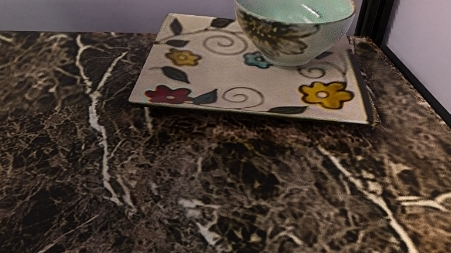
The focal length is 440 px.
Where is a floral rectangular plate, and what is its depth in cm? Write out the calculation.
Location: (192, 68)
Endpoints: (146, 59), (363, 78)
Span in pixels = sqrt((363 - 146)^2 + (78 - 59)^2) = 218 px
True span ≈ 21.0 cm
Depth = focal length * true span / span in pixels = 440 * 21.0 / 218 = 42.4 cm
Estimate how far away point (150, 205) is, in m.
0.300
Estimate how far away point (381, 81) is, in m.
0.465
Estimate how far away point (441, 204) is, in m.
0.320
